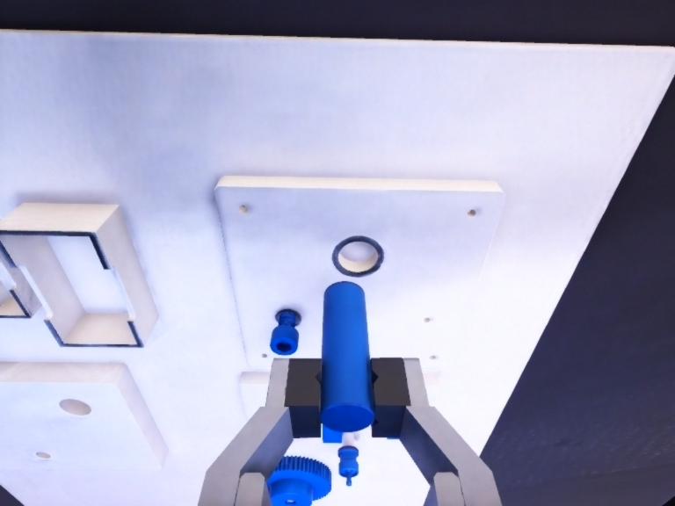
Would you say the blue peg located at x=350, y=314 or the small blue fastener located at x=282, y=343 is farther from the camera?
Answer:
small blue fastener
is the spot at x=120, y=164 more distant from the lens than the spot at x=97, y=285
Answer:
No
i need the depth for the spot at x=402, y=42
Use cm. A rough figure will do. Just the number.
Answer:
12
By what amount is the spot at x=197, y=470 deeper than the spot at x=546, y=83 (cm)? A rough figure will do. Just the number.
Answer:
17
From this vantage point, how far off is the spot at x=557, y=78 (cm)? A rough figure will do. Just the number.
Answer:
13
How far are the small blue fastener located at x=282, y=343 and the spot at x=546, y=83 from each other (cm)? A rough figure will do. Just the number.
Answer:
15
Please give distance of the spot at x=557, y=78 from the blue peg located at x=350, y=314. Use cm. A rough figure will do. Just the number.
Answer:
11
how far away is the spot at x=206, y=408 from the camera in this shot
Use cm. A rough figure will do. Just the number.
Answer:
25
